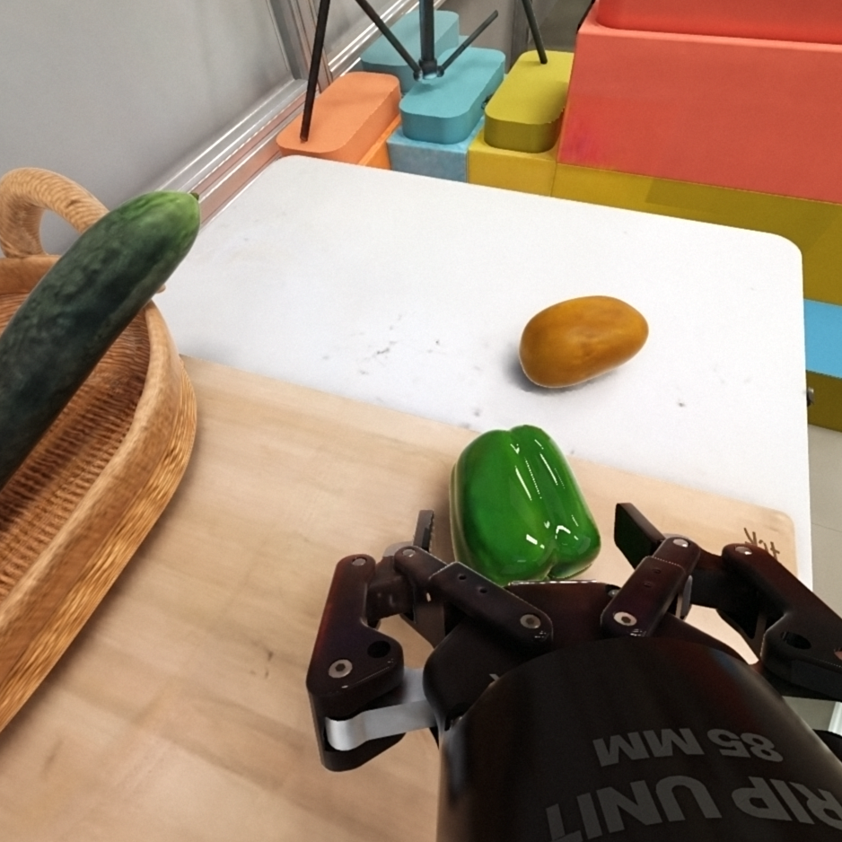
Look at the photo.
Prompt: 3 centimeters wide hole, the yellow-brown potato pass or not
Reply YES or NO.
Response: NO

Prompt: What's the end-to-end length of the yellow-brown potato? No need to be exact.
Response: about 9 centimeters

